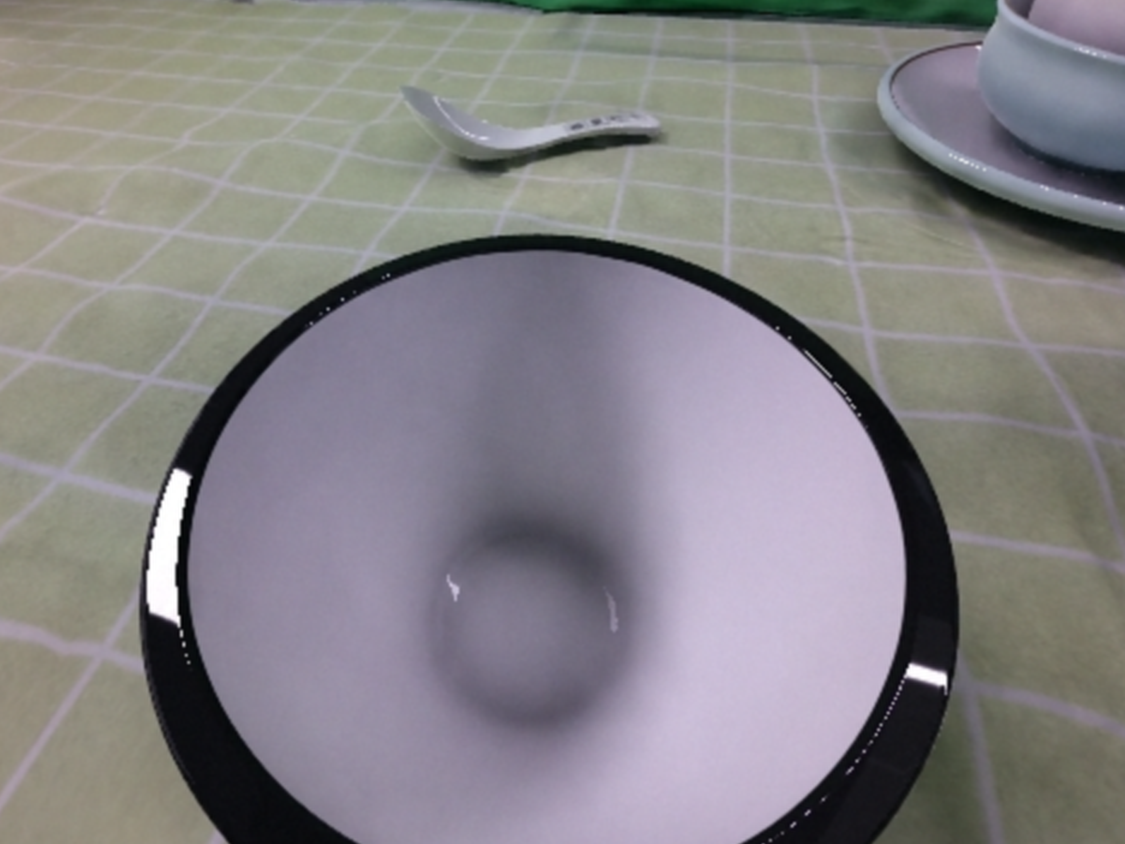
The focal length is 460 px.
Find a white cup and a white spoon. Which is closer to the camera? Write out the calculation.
White cup: at (546, 539), depth ≈ 11.4 cm
White spoon: at (496, 140), depth ≈ 23.6 cm
Depths: 11.4 < 23.6
Closer: white cup
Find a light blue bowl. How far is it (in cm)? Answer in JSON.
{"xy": [1073, 99], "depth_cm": 16.9}
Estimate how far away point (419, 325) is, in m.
0.072
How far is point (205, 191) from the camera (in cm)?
22.0
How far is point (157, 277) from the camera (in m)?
0.183
